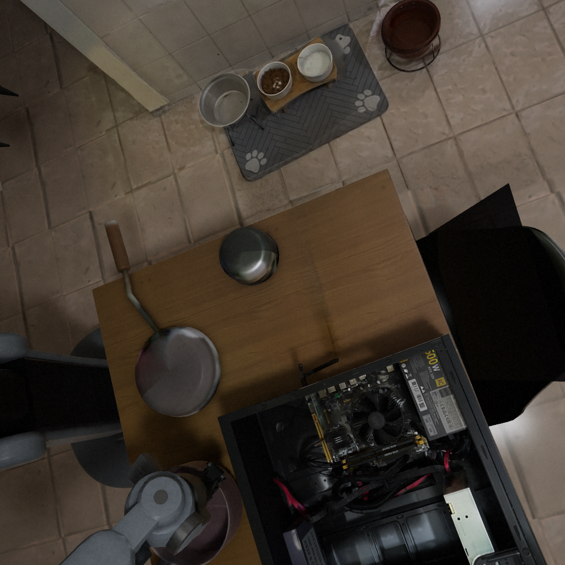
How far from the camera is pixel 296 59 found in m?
1.943

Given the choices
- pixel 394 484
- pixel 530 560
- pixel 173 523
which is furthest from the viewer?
pixel 394 484

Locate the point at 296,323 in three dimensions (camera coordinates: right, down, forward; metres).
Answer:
(0.028, 0.085, 1.093)

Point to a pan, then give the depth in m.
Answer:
[178,366], 1.106 m

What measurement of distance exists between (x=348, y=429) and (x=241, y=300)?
348mm

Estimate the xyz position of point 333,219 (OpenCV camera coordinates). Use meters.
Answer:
(0.107, -0.131, 1.103)

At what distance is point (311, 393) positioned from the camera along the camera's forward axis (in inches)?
34.44

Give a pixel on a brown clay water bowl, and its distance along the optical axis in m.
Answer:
(406,23), 1.806 m

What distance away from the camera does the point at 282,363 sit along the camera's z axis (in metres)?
1.088

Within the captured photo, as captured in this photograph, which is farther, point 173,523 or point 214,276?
point 214,276

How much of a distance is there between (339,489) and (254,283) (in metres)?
0.443

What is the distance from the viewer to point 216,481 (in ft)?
2.969

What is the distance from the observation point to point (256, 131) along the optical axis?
2033mm

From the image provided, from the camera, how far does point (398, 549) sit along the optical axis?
0.968m

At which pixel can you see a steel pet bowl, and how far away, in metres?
[230,88], 1.940 metres

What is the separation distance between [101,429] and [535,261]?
1.118 meters

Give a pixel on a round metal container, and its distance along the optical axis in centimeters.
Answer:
(249, 265), 107.6 centimeters

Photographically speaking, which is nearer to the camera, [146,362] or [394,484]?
[394,484]

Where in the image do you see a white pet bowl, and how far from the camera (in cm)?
(310, 57), 191.7 cm

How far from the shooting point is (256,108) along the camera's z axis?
6.719 ft

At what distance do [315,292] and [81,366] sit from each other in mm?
684

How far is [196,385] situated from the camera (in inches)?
42.81
